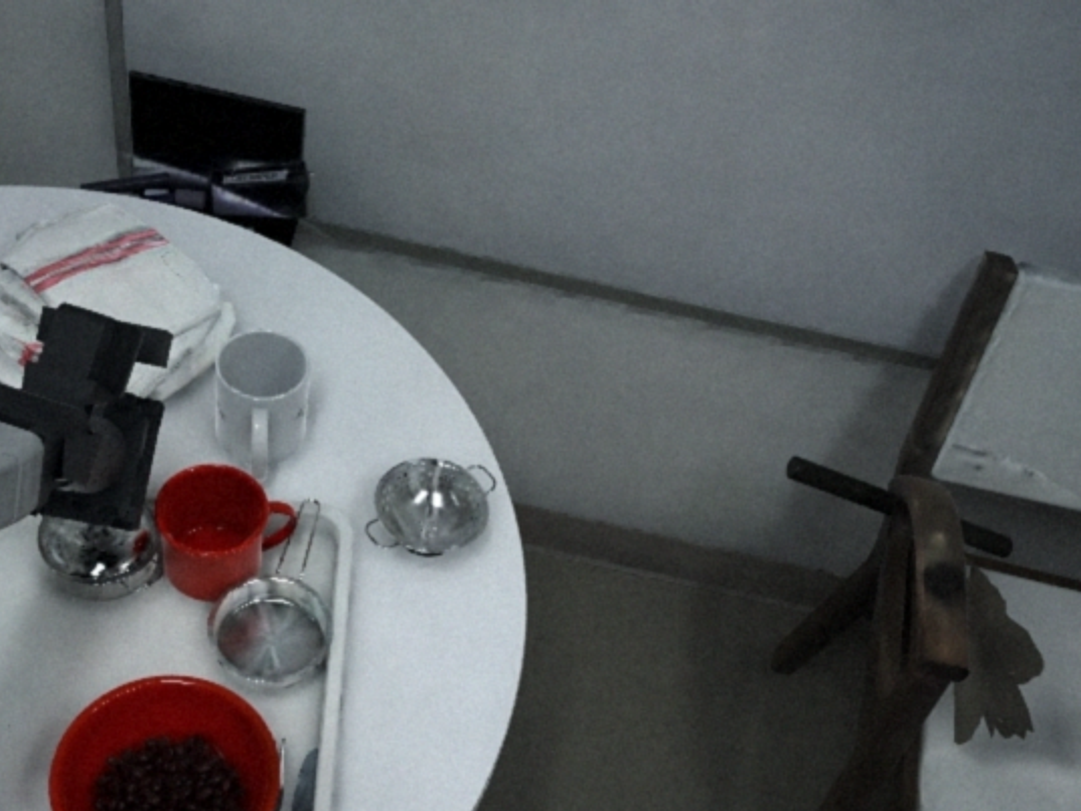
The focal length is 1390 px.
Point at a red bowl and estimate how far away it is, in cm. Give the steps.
Location: (75, 787)
Opposite edges: (48, 779), (279, 779)
Size in pixels = 279 − 48 = 231 px
True size ≈ 16.2 cm
Depth = focal length × true size / size in pixels = 1390 × 16.2 / 231 = 97.5 cm
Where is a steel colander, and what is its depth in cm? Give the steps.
Location: (401, 502)
Opposite edges: (374, 496), (489, 518)
Size in pixels = √((489 − 374)² + (518 − 496)²) = 117 px
True size ≈ 10.0 cm
Depth = focal length × true size / size in pixels = 1390 × 10.0 / 117 = 118.8 cm
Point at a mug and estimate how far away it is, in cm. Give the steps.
Location: (274, 405)
Opposite edges: (215, 404), (307, 404)
Size in pixels = 307 − 215 = 92 px
True size ≈ 7.9 cm
Depth = focal length × true size / size in pixels = 1390 × 7.9 / 92 = 119.4 cm
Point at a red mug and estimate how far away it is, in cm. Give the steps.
Location: (226, 532)
Opposite edges: (168, 579), (253, 478)
Size in pixels = √((253 − 168)² + (579 − 478)²) = 132 px
True size ≈ 11.1 cm
Depth = focal length × true size / size in pixels = 1390 × 11.1 / 132 = 116.9 cm
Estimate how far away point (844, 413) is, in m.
1.803
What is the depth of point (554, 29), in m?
1.432
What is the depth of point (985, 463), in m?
1.636
